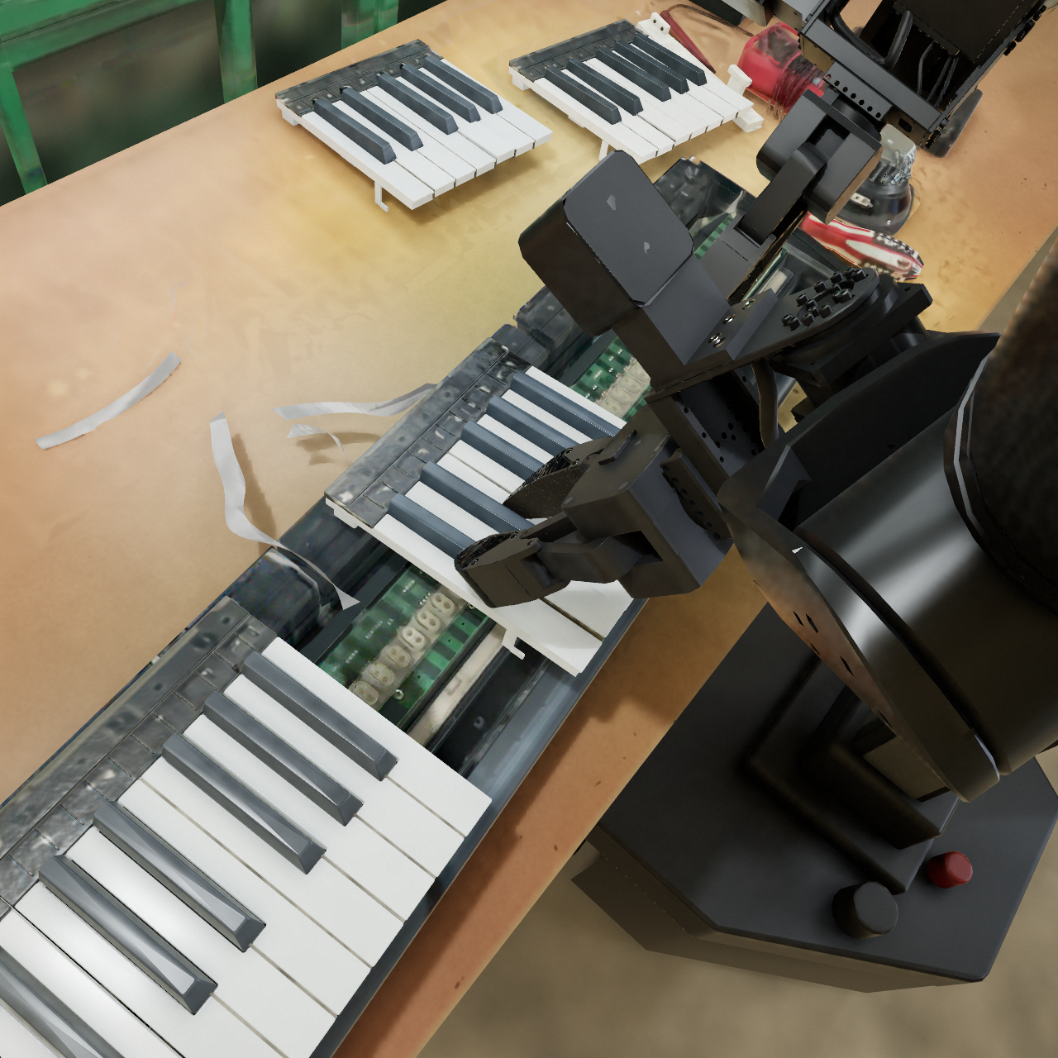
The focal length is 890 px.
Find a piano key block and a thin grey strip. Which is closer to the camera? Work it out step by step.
Piano key block: at (387, 128), depth ≈ 75.6 cm
Thin grey strip: at (77, 429), depth ≈ 58.9 cm
Compare the depths: 58.9 < 75.6
Closer: thin grey strip
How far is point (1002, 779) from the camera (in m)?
1.101
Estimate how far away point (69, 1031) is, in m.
0.363
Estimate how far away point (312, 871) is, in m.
0.419
